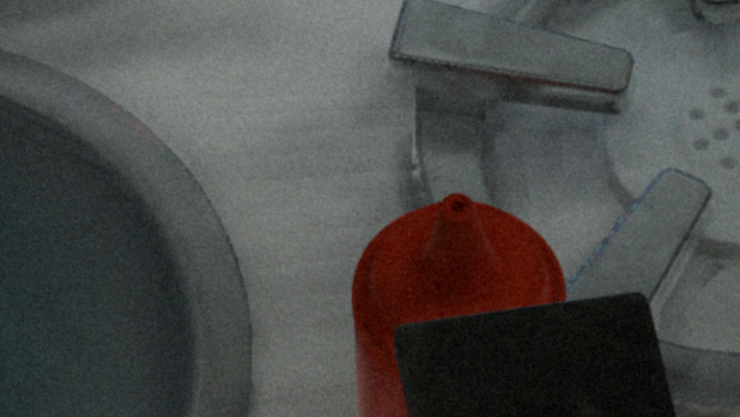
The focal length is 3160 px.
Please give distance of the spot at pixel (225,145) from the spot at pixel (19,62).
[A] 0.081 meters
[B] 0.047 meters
B

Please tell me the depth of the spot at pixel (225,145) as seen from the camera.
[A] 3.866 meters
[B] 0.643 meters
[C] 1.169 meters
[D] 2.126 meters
B

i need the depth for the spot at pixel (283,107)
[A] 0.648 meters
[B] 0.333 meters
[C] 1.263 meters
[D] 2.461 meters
A

